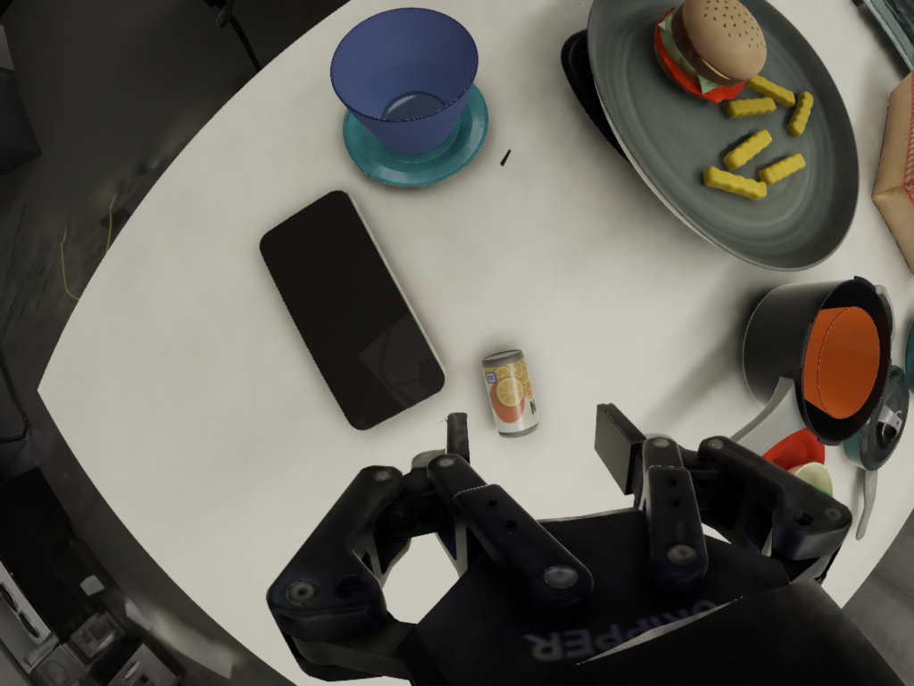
The in-plane displacement between the gripper axis and the black smartphone amounts to 9.5 cm left and 4.5 cm up.
Aligning the TCP with the toy hamburger requires a shift to the right.
The fingertips would come level with the black smartphone after a forward move of 9.8 cm.
